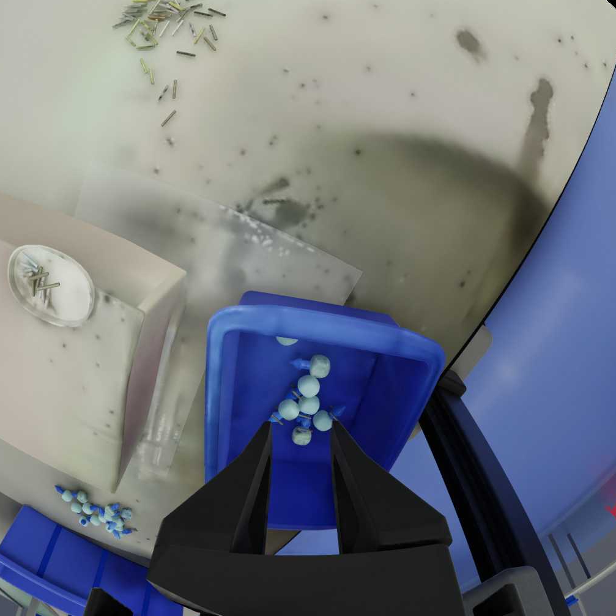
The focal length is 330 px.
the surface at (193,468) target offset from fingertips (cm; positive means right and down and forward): -8.6, +10.3, +5.7
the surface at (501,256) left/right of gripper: right
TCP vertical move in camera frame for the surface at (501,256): up
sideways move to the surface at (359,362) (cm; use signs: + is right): +3.6
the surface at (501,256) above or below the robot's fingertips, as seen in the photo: above
